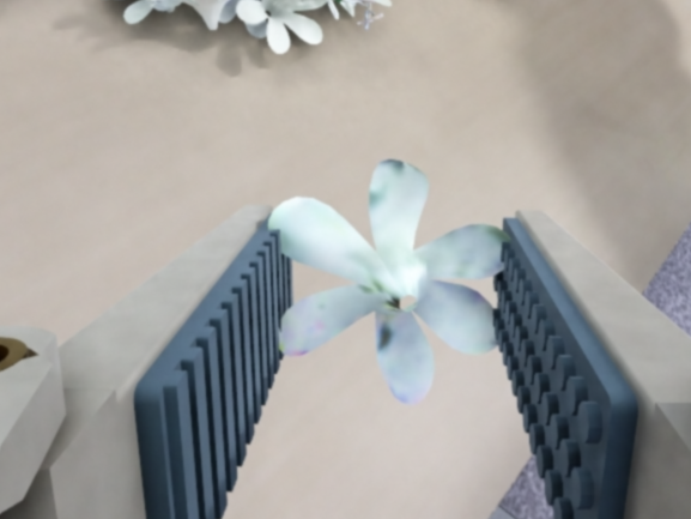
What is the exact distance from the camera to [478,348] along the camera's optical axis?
0.321 ft

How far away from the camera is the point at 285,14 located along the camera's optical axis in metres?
0.23

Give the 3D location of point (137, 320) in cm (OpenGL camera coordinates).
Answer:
(-1.8, -0.5, -6.0)

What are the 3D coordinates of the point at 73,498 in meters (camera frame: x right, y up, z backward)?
(-0.016, -0.014, -0.041)

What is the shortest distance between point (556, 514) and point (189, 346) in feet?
0.12

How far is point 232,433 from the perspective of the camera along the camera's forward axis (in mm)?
68

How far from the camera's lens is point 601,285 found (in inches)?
2.65

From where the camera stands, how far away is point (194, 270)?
7.3 centimetres

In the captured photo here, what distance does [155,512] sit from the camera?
0.174 ft

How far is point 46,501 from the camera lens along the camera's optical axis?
0.128 ft

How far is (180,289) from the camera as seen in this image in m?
0.07

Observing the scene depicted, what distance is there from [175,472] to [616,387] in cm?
3.4

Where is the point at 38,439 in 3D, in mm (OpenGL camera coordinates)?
(-17, -10, -38)

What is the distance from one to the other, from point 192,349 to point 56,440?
16 mm

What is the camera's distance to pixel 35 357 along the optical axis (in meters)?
0.04
